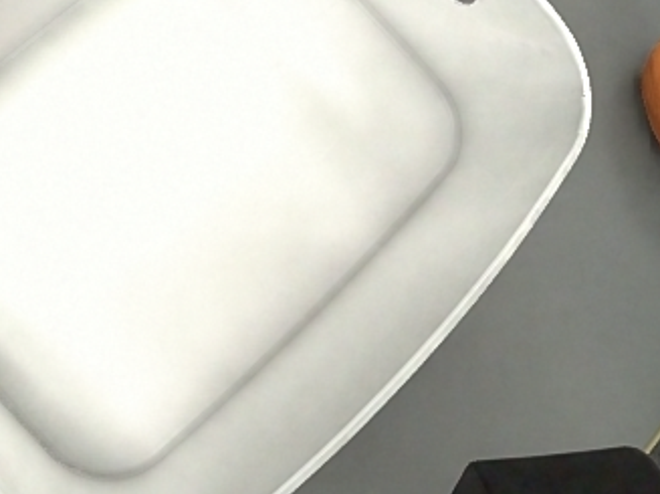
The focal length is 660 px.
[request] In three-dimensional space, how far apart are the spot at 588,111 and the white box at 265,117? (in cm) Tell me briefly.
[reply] About 14.5 centimetres, straight-line.
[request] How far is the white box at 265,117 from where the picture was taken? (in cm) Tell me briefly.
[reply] It's 29.9 centimetres away.
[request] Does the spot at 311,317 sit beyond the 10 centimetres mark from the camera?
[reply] Yes.
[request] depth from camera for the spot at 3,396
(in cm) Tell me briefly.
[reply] It's 24.7 centimetres away.
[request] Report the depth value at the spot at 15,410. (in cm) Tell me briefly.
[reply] Roughly 24.8 centimetres from the viewpoint.
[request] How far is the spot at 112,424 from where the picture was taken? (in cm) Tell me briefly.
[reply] The camera is 26.3 centimetres from the spot at 112,424.
